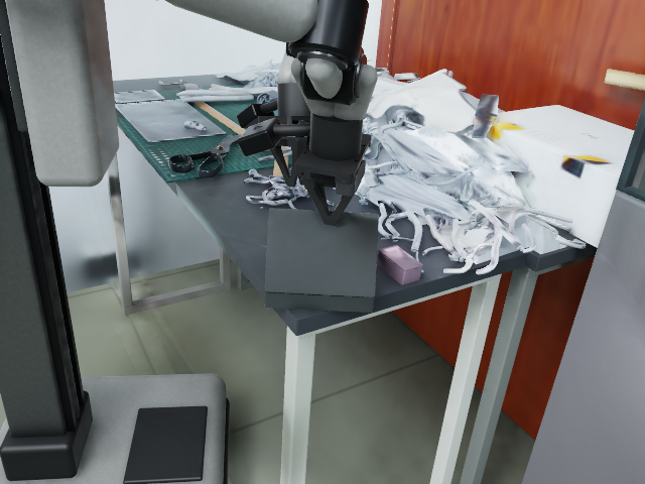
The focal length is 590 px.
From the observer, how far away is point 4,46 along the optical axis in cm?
78.2

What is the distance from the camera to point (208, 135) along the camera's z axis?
1.267 m

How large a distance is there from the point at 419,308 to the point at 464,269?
1.075m

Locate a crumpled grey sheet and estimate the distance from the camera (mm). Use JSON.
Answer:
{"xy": [408, 200], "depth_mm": 985}

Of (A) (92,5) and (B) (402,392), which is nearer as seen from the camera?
(A) (92,5)

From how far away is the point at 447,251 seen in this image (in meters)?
0.892

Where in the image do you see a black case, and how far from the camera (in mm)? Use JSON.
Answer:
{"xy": [323, 263], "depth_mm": 725}

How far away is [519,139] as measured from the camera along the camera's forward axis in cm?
102.4

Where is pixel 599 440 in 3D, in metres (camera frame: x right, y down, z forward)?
(0.442, 0.316, 0.949)

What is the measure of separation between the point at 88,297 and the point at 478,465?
1409mm

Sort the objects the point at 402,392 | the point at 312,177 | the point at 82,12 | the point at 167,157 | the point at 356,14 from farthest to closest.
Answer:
the point at 402,392 > the point at 167,157 > the point at 82,12 > the point at 312,177 > the point at 356,14

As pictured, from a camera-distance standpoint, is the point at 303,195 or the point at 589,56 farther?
the point at 589,56

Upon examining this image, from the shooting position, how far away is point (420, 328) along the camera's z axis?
6.254ft

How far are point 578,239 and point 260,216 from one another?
1.687 feet

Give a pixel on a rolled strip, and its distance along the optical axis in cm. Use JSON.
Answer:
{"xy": [432, 226], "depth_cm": 94.6}

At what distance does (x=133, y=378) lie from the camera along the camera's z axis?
139.8 centimetres

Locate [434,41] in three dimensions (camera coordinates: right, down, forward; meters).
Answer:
(0.302, -0.538, 1.598)

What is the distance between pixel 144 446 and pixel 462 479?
25.50 inches

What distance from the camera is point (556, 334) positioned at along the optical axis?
1423 mm

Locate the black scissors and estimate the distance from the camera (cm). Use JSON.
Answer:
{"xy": [213, 157], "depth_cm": 113.1}

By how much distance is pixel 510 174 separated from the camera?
104.1cm
